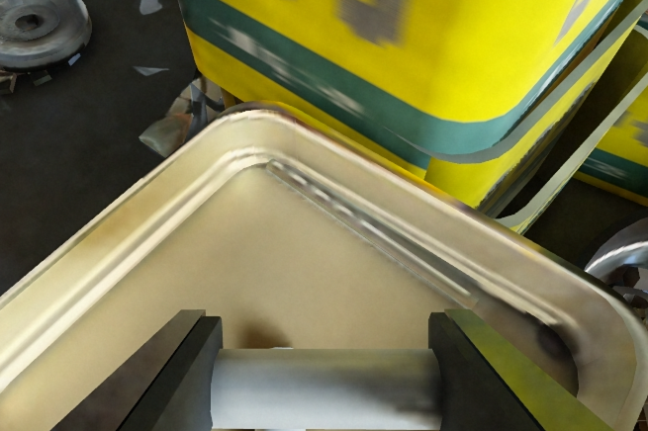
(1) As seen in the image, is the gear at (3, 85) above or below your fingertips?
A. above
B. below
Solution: A. above
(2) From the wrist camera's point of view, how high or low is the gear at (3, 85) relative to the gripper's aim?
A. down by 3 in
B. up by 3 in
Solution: B. up by 3 in
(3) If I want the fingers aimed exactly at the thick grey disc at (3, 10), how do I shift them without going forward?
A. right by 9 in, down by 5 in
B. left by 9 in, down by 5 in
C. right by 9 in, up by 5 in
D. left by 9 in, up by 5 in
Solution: D. left by 9 in, up by 5 in
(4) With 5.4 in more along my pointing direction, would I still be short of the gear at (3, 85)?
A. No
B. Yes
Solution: B. Yes
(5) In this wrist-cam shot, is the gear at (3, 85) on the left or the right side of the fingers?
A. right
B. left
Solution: B. left
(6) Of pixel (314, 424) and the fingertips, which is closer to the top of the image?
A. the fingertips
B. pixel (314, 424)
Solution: A. the fingertips
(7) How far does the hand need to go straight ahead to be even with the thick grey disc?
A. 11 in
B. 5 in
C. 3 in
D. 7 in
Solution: A. 11 in
